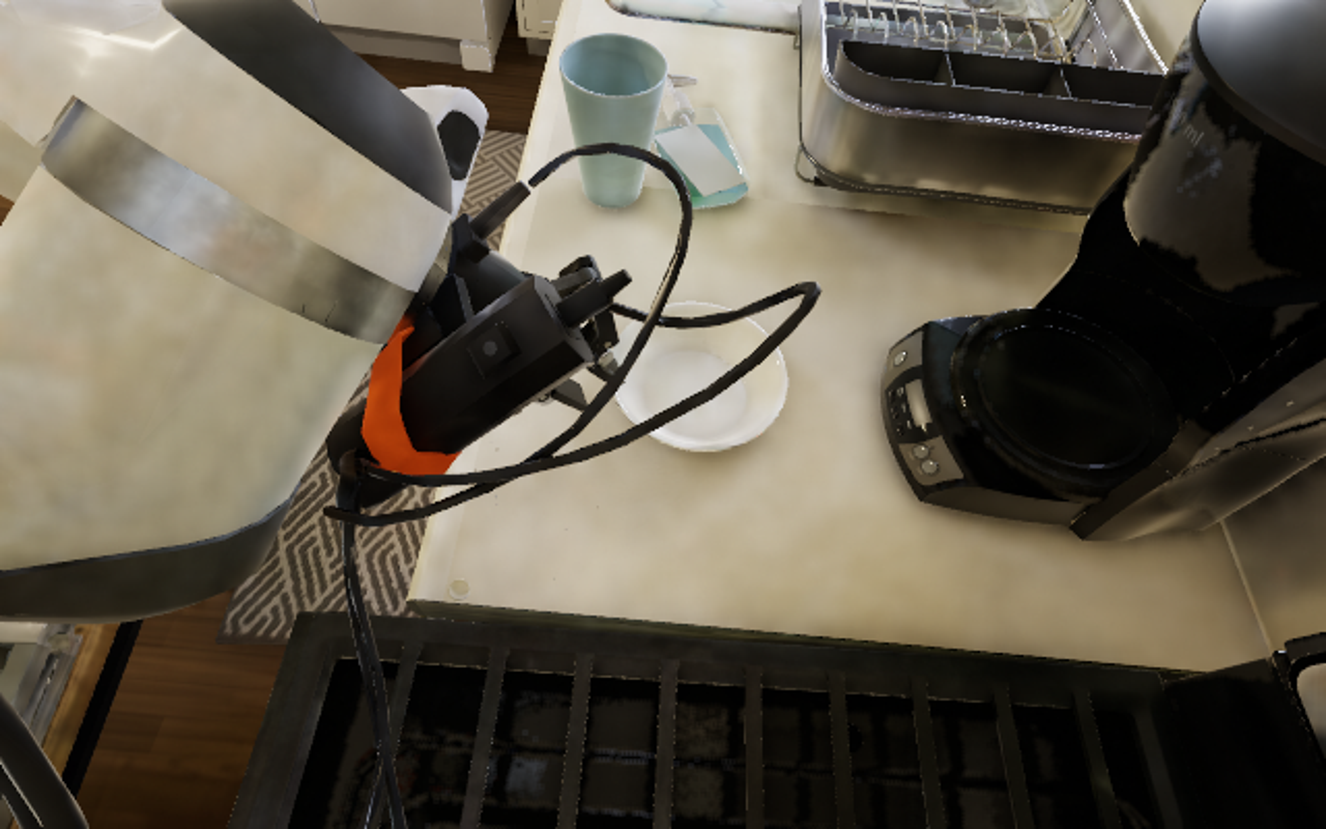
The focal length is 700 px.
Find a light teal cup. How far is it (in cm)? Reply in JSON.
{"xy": [608, 110], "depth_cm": 55.8}
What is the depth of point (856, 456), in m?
0.543
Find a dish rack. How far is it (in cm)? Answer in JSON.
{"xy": [850, 158], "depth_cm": 60.6}
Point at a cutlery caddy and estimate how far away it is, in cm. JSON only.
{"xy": [985, 77], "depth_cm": 58.6}
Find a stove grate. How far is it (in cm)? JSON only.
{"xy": [514, 641], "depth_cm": 41.8}
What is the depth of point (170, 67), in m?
0.164
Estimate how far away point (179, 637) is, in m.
1.287
